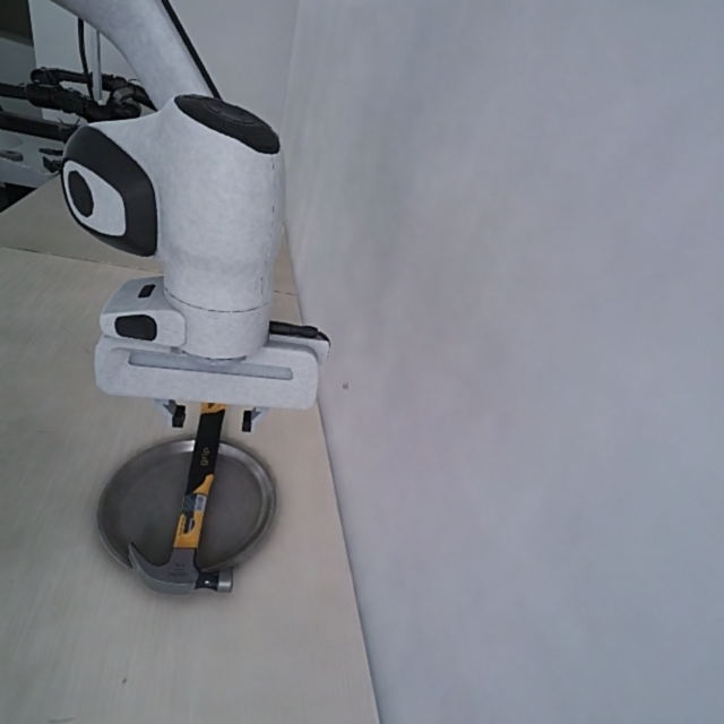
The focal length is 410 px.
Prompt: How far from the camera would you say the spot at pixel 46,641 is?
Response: 14.7 in

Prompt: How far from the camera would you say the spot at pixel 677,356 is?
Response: 6.8 in

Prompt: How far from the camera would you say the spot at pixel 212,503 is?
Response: 20.8 in

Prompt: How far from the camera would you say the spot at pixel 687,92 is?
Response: 7.1 in

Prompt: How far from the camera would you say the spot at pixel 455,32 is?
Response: 15.3 in

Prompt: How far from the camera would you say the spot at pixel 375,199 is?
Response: 22.1 in

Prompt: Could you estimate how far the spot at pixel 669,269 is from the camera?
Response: 7.1 in

